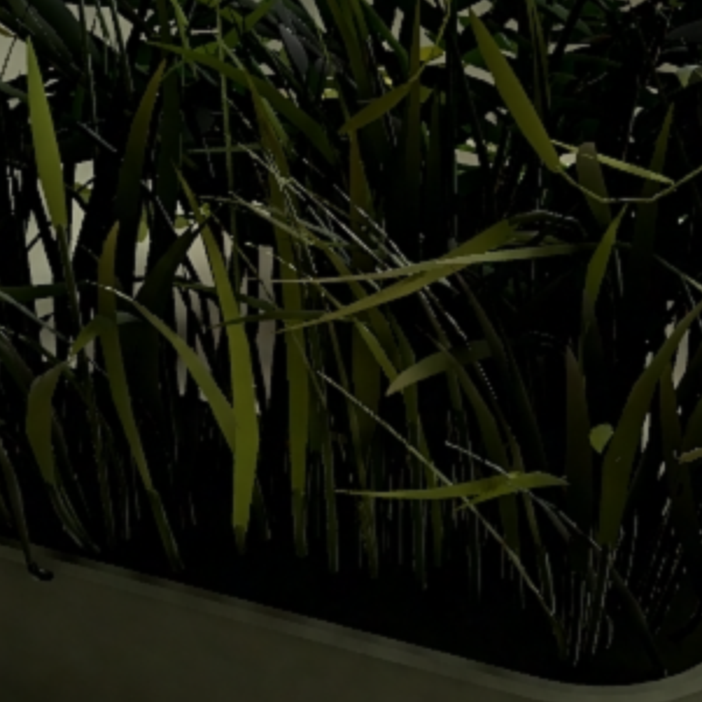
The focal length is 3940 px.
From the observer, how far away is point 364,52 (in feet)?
2.545

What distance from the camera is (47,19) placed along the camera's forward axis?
842mm

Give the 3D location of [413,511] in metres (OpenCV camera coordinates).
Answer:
(0.013, 0.033, 0.805)

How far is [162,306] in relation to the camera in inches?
30.96

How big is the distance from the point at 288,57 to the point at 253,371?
0.324ft

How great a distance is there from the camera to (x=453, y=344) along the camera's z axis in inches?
30.94

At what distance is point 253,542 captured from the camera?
83.2 cm

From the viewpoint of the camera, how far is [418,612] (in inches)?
32.10

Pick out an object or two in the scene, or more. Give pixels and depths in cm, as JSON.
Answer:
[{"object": "potted grass plant", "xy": [458, 658], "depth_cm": 80.1}]

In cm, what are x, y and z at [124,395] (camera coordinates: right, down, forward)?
(-4.5, 0.9, 79.2)

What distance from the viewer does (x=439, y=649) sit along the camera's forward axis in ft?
2.653

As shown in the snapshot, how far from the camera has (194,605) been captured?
0.817 meters

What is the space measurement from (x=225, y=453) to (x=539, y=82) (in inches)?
5.09
